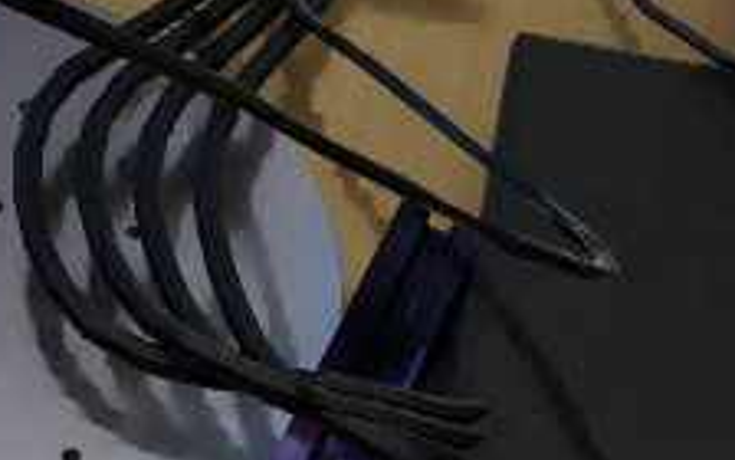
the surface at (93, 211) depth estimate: 0.804 m
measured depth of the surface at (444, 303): 0.811 m
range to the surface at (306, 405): 0.770 m
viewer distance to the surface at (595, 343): 0.802 m
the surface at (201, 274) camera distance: 0.843 m
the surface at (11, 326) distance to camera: 0.824 m
